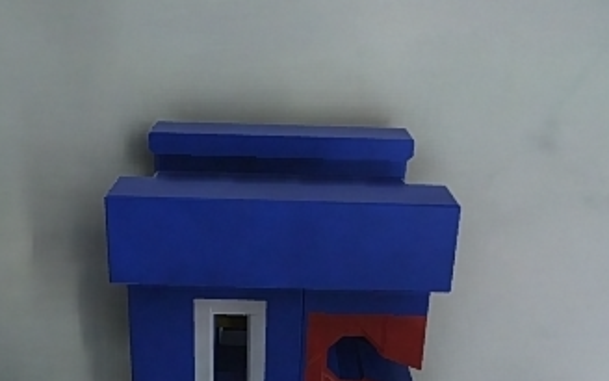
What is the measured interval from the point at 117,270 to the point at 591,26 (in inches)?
4.40

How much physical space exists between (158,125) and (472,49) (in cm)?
6.6

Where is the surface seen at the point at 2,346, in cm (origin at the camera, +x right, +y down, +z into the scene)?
(-6.2, 3.2, 15.5)

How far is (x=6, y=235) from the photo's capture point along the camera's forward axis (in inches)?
6.18

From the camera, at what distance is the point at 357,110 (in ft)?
0.533

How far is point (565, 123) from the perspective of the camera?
0.539 feet

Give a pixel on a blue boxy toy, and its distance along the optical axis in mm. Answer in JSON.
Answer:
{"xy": [325, 248], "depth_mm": 111}

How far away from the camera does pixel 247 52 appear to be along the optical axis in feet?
0.533

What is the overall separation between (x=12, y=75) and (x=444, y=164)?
9.1 cm

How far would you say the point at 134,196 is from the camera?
0.108m

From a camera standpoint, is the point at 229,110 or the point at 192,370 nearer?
the point at 192,370

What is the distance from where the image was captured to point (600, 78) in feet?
0.542

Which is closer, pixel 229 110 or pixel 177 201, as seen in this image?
pixel 177 201

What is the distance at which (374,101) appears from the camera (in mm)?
163

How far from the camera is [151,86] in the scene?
6.33 inches

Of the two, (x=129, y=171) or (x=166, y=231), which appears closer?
(x=166, y=231)

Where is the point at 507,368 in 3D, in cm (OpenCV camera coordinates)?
(4.2, 3.7, 16.0)

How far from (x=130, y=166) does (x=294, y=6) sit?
47 mm
